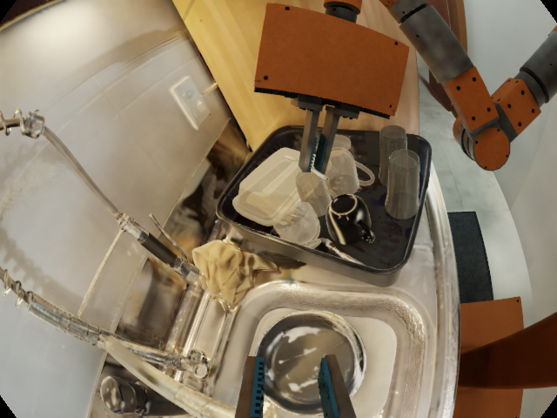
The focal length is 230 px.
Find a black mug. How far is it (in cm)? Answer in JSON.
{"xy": [350, 212], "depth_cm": 37.0}
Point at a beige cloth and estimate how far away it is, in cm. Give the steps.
Position in the image: (243, 266)
Edge pixels: (209, 242), (251, 289)
Apparent size = √((251 - 209)² + (289 - 242)²) = 63 px
Actual size ≈ 13.6 cm
Depth = focal length · actual size / apparent size = 230 · 13.6 / 63 = 49.7 cm
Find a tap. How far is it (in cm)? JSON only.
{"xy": [150, 374], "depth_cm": 15.9}
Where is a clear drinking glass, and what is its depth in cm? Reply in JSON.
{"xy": [406, 186], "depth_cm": 33.8}
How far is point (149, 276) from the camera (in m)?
0.371
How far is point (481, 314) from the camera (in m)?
0.613
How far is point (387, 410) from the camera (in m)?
0.294
